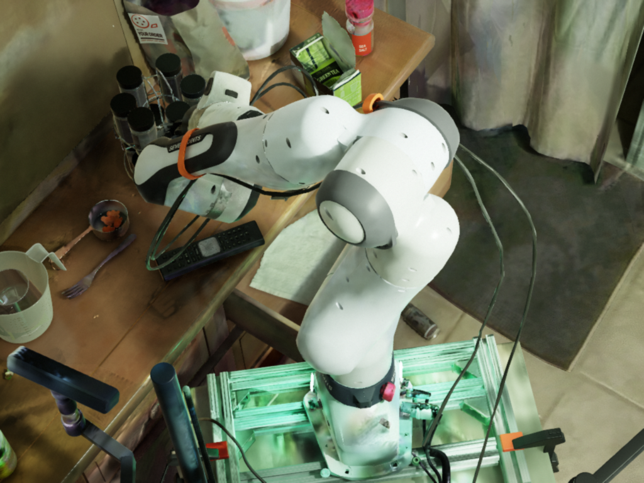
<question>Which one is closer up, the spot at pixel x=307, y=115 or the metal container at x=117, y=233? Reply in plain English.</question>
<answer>The spot at pixel x=307, y=115 is in front.</answer>
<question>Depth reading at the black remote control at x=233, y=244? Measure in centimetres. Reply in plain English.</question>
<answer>I'd say 218 cm.</answer>
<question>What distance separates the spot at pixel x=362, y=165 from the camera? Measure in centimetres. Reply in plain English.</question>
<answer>149 cm, roughly.</answer>
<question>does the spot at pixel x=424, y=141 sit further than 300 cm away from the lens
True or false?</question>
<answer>False</answer>
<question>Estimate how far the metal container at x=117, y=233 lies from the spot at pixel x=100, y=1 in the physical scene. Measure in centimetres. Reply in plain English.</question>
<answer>I get 41 cm.</answer>
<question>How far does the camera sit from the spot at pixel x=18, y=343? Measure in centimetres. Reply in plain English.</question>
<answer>Its depth is about 212 cm.</answer>
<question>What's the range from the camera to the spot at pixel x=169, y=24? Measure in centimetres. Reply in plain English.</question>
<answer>Roughly 218 cm.</answer>
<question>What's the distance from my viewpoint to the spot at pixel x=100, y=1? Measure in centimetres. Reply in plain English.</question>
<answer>Around 216 cm.</answer>
